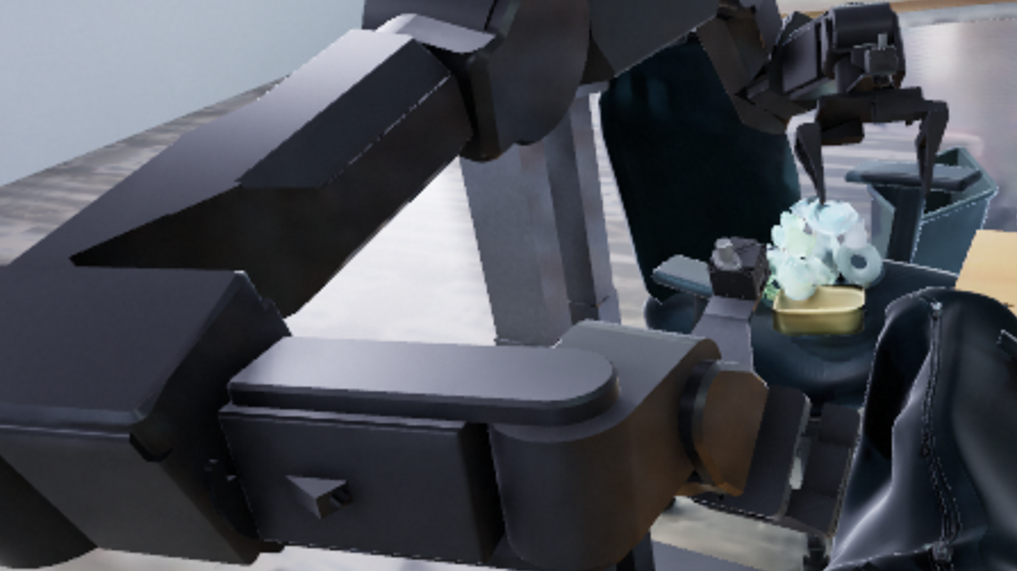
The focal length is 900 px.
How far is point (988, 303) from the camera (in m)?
0.831
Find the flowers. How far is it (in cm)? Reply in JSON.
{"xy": [831, 214], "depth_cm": 182.6}
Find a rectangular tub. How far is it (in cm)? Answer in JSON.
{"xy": [836, 319], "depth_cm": 169.2}
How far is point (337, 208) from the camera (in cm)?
48.2
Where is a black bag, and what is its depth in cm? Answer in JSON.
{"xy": [963, 392], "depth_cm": 70.6}
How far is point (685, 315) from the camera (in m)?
1.801
